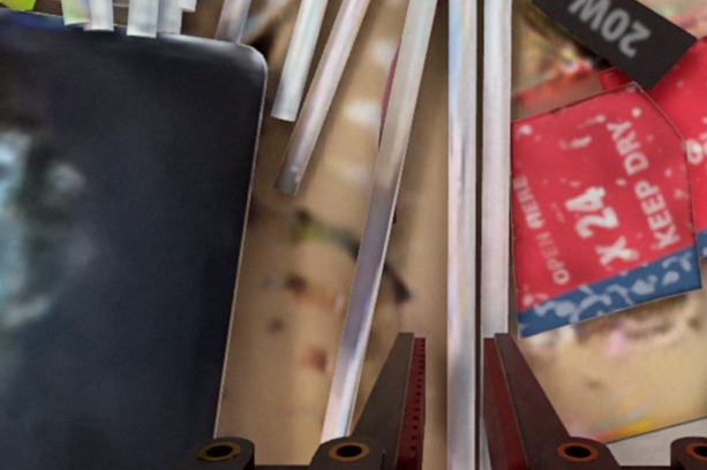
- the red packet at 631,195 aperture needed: 2.0 inches.
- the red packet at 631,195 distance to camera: 7.5 inches.
